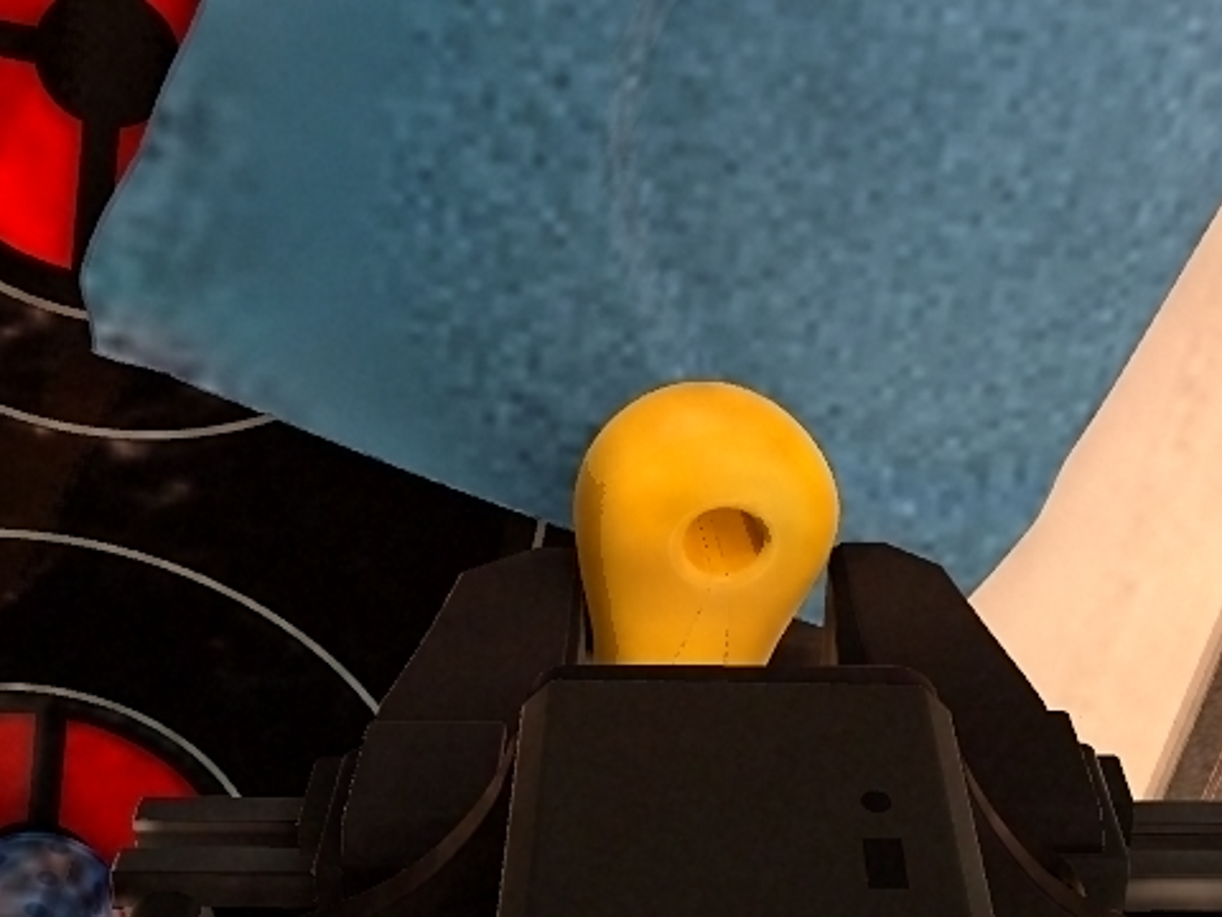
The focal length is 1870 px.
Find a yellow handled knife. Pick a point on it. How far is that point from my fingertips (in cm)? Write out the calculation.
Where the fingertips would meet: pixel (703, 615), depth ≈ 19.5 cm
Yellow handled knife: pixel (663, 520), depth ≈ 17.5 cm
Ahead = object depth − fingertip depth = 17.5 − 19.5 = -2.0 cm
Right of the fingertips ≈ -0.4 cm
Down from the fingertips ≈ -1.1 cm
Straight-line distance = √(ahead² + right² + down²) = √((-2.0)² + (-0.4)² + (-1.1)²) = 2.3 cm
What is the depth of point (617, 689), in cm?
12.0
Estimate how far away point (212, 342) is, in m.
0.210
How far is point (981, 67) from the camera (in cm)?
20.2
